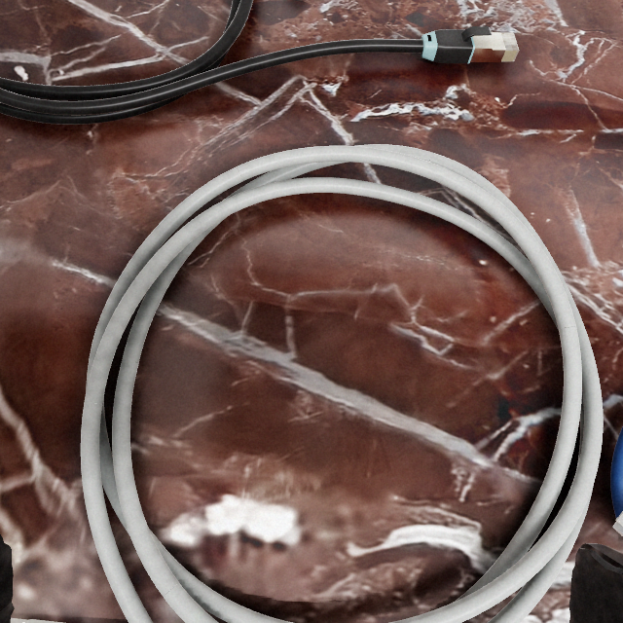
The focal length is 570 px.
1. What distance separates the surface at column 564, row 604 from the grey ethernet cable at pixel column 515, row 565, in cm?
2.9 cm.
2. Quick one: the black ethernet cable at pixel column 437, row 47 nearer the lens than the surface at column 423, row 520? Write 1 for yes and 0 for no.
0
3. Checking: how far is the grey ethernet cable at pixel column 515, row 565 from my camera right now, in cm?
18.4 cm.
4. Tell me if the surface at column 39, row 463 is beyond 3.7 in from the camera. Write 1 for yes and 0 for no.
1
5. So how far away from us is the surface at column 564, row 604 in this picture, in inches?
7.6 in.
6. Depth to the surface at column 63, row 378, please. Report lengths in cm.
20.8 cm.
